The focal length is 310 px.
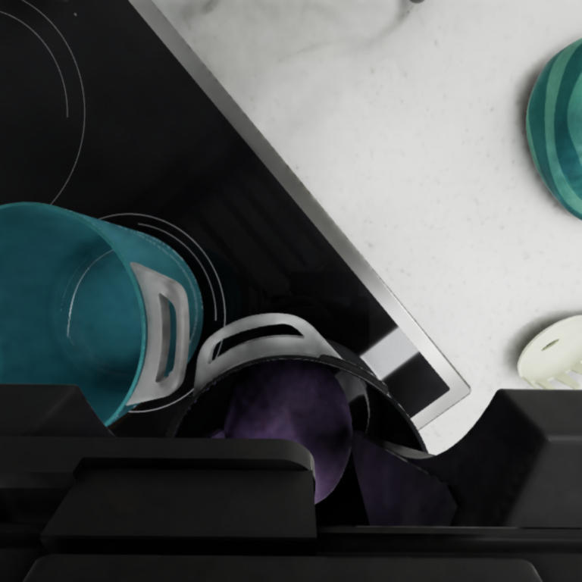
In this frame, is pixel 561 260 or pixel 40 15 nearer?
pixel 561 260

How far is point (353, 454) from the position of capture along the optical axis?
14.9 centimetres

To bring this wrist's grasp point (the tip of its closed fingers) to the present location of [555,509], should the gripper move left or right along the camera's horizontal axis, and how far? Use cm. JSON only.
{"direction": "right", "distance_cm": 4.4}

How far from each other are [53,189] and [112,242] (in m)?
0.141

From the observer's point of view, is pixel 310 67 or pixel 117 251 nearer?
pixel 117 251

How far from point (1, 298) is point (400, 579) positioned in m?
0.232

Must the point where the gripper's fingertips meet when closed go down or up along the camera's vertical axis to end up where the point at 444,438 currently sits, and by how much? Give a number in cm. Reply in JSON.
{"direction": "down", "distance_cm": 2.4}

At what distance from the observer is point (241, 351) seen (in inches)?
5.21

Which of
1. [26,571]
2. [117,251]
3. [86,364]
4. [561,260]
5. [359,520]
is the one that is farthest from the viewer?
[86,364]

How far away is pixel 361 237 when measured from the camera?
0.203 meters

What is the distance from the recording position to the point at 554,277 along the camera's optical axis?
192 mm

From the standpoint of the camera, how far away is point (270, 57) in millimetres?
206

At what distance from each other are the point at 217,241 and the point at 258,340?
10.2 centimetres

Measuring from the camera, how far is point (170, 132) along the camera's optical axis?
8.26 inches

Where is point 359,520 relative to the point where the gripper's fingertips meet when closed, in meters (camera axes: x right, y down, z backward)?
(0.038, 0.051, -0.012)

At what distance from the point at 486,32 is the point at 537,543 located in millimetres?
262

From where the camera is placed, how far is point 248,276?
208 mm

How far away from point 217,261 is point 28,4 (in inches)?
8.96

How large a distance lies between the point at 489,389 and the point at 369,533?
0.203m

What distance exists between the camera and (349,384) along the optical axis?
0.658ft

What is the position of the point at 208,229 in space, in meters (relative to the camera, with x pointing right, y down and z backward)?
(-0.057, -0.042, -0.209)

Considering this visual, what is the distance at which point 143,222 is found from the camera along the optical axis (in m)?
0.214

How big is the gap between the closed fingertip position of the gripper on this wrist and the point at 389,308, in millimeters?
100

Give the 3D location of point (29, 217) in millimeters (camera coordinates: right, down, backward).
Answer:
(-129, -36, -151)

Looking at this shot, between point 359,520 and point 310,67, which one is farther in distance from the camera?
point 310,67

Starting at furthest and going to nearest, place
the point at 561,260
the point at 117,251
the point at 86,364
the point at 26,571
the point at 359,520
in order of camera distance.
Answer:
the point at 86,364 > the point at 561,260 > the point at 359,520 > the point at 117,251 > the point at 26,571

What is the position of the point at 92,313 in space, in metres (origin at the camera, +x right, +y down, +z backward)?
(-0.141, 0.016, -0.219)
